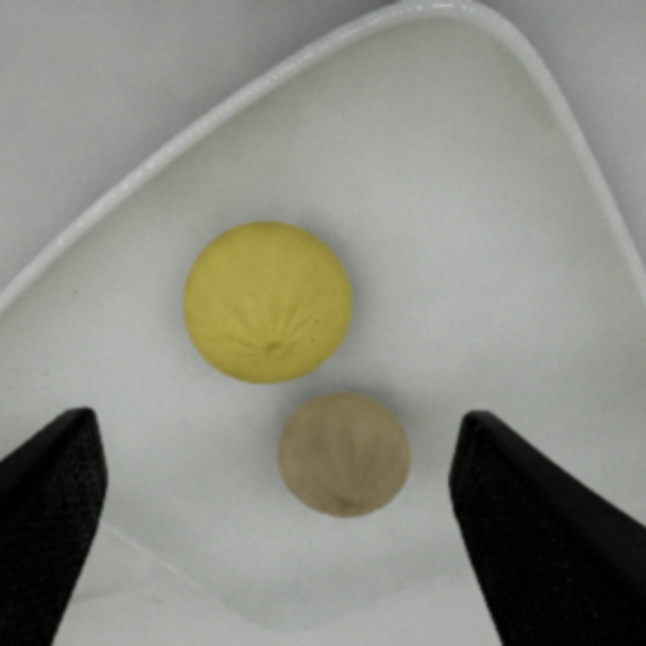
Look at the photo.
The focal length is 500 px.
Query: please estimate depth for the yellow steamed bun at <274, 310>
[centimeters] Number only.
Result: 14.2
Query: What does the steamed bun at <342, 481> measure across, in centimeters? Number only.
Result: 4.9
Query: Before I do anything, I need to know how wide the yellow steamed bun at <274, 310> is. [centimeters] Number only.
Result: 5.1
